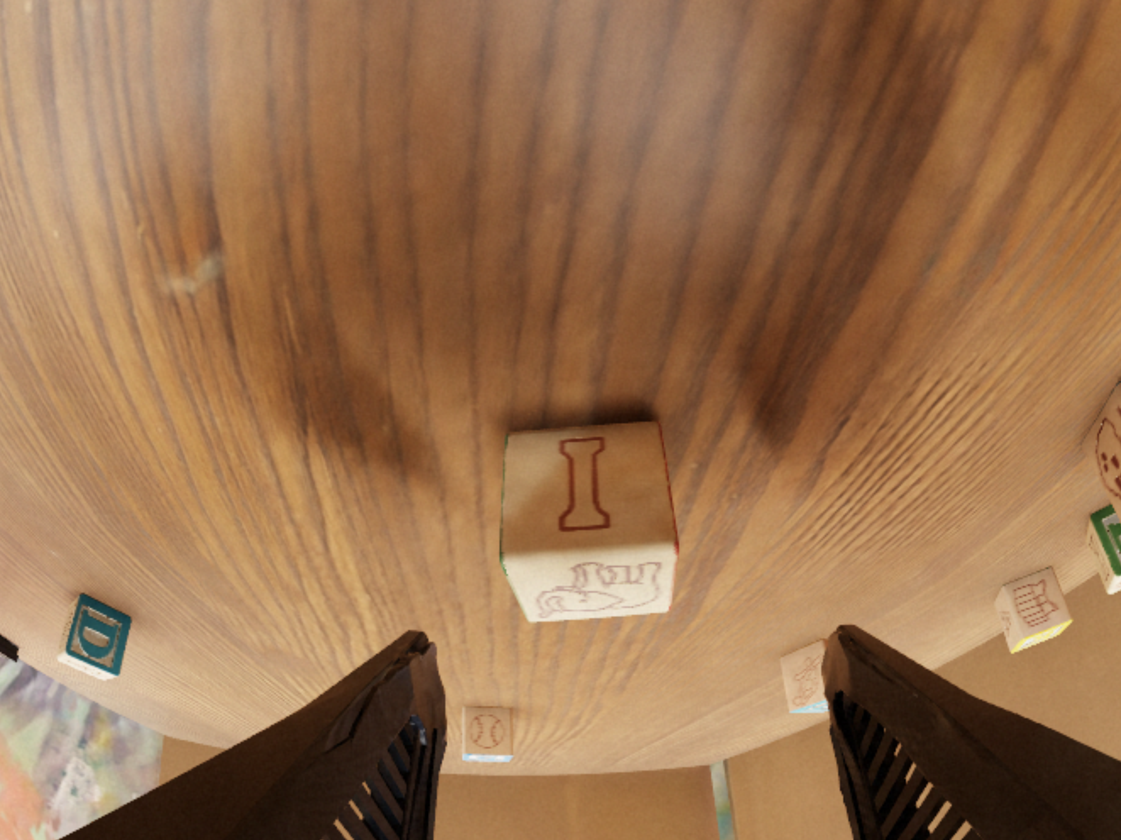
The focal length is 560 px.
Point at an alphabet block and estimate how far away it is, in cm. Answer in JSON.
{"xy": [583, 512], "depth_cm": 9.7}
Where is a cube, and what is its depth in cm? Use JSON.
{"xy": [478, 739], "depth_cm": 29.1}
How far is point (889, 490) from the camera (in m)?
0.14
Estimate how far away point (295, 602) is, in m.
0.17
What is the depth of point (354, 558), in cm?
14.6
